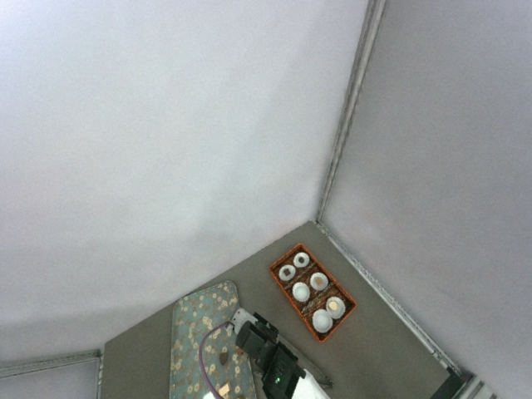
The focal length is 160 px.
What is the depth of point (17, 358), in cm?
48.0
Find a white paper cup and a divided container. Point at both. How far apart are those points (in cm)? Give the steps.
White paper cup: at (303, 293), depth ≈ 70.0 cm
Divided container: at (313, 300), depth ≈ 65.2 cm
Gap across the image ≈ 2.9 cm
Depth gap = 70.0 − 65.2 = 4.8 cm
Total distance = √(gap across the image² + depth gap²) = √(2.9² + 4.8²) = 5.6 cm
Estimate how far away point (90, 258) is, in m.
0.38
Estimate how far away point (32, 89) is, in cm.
19.1
